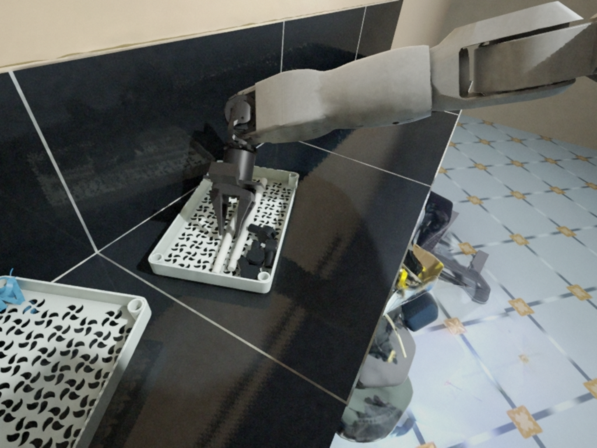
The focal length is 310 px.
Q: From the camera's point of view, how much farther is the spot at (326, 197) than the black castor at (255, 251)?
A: 8 inches
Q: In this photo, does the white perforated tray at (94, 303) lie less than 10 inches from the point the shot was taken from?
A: no
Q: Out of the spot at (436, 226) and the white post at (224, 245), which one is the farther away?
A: the spot at (436, 226)
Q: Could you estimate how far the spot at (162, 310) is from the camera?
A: 19 inches
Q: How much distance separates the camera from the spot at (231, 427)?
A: 14 inches
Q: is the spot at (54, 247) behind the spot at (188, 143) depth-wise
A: no
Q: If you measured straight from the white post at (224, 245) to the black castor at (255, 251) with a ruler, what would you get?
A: 2 inches
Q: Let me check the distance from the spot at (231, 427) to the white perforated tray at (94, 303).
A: 10 inches
